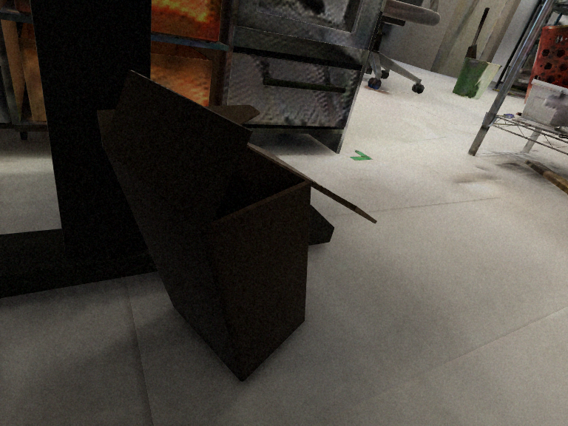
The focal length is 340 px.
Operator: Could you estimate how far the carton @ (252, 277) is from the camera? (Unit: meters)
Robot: I'd say 0.244 meters.
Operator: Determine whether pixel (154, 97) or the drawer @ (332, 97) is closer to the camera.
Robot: Pixel (154, 97) is in front.
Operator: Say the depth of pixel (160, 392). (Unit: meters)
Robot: It's 0.294 meters away.
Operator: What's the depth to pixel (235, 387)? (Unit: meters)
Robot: The depth is 0.311 meters.
